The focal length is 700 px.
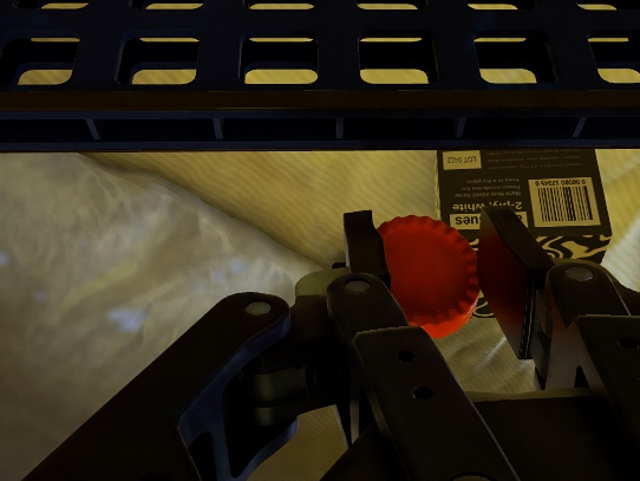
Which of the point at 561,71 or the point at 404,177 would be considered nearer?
the point at 561,71

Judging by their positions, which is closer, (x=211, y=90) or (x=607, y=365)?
(x=607, y=365)

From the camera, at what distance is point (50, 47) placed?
0.224 metres

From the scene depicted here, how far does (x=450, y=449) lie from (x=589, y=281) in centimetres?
5.9

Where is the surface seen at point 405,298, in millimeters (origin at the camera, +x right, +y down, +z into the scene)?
(22, 15, 176)

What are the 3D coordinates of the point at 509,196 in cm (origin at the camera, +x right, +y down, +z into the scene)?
(13.4, -3.1, 48.9)

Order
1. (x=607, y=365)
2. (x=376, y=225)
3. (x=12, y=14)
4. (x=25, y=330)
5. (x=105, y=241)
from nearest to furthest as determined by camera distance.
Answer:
(x=607, y=365)
(x=12, y=14)
(x=25, y=330)
(x=105, y=241)
(x=376, y=225)

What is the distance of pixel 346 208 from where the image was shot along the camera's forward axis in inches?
24.81

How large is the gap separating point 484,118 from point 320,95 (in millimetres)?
52

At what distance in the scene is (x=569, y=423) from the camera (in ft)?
0.307

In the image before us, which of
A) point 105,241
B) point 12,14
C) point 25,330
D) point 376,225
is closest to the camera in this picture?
point 12,14

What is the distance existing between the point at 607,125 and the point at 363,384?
5.65 inches

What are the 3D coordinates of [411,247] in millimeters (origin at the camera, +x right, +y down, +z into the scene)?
(24, 2, 184)

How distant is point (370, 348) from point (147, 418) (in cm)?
3.3

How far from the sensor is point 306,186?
604 millimetres

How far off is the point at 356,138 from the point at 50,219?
392 millimetres

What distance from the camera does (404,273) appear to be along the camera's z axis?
0.590 feet

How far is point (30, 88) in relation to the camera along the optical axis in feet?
0.645

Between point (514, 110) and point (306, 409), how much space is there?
0.110 meters

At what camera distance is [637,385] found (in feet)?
0.299

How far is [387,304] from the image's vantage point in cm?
12.1

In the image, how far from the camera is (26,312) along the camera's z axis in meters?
0.522

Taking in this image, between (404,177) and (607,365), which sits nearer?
(607,365)
